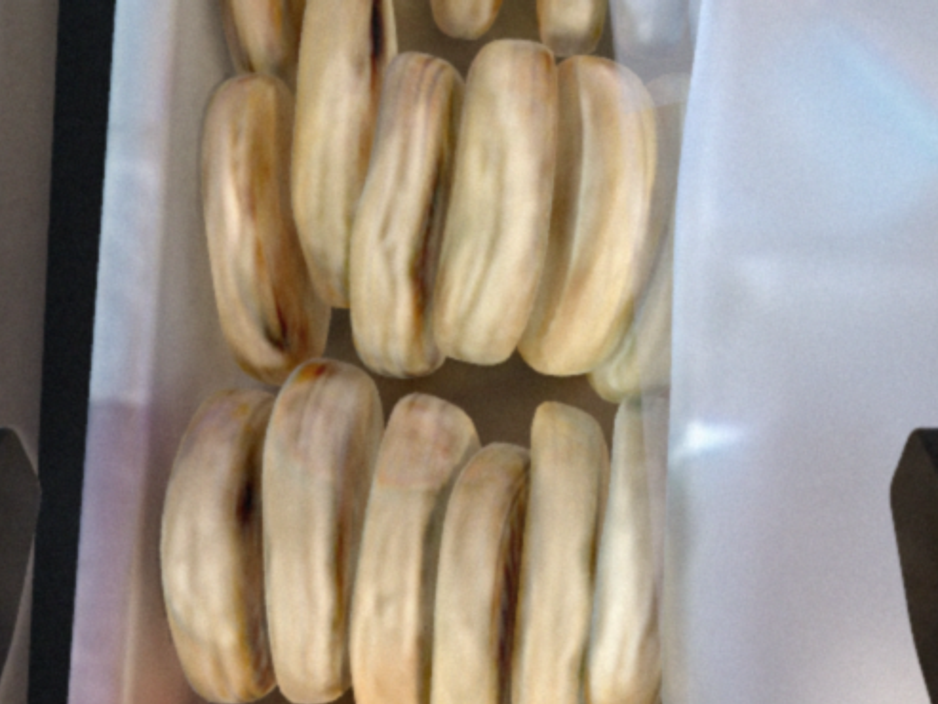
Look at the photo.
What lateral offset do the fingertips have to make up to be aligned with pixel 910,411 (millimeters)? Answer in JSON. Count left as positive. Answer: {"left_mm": -103}
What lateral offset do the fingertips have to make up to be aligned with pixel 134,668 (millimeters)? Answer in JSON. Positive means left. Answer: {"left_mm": 87}
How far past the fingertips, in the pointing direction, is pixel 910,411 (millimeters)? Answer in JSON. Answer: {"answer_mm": 111}
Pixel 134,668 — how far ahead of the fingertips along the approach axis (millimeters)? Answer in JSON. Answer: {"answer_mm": 69}
